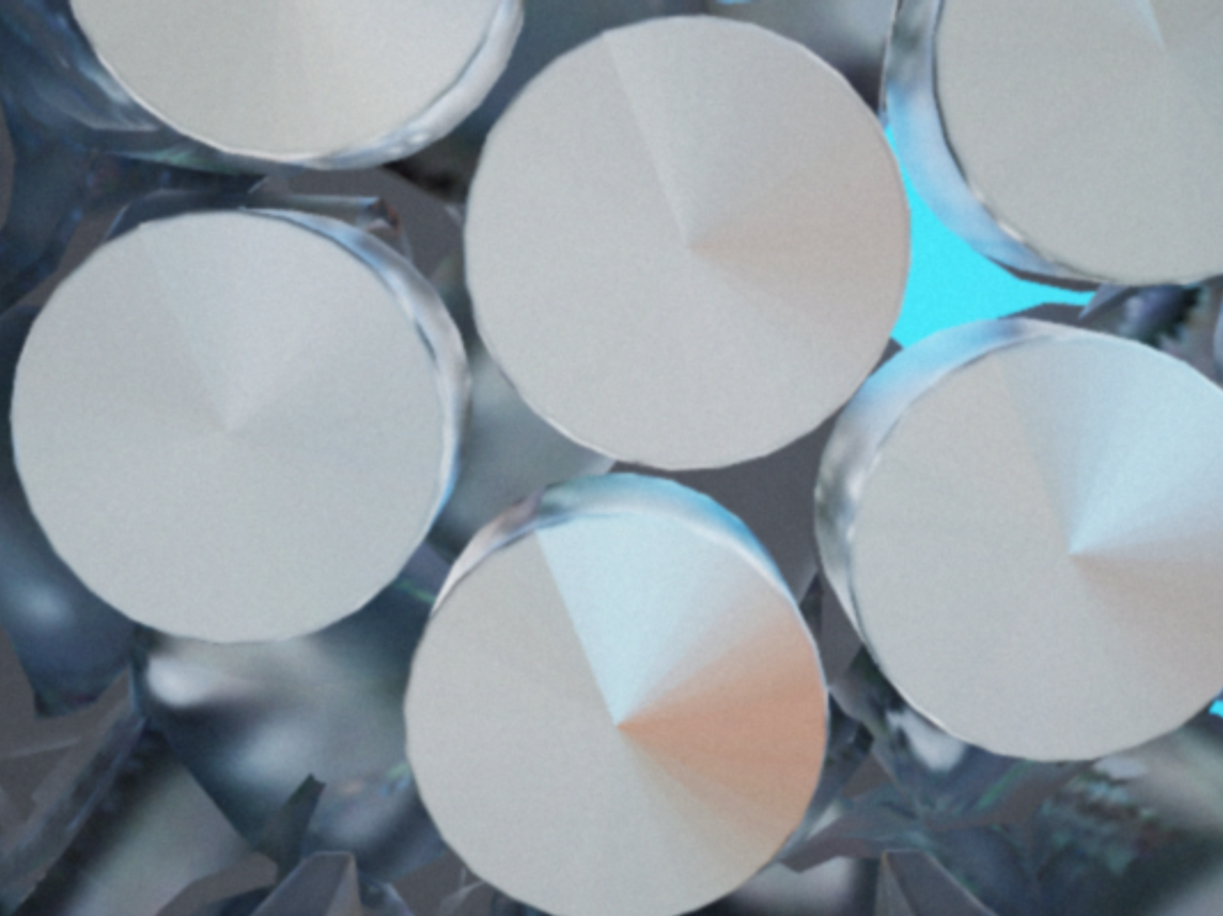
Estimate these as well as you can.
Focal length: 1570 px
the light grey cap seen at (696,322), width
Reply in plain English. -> The light grey cap seen at (696,322) is approximately 1.1 inches in width.
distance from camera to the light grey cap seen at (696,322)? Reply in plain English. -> The camera sees the light grey cap seen at (696,322) at a depth of 3.8 inches.
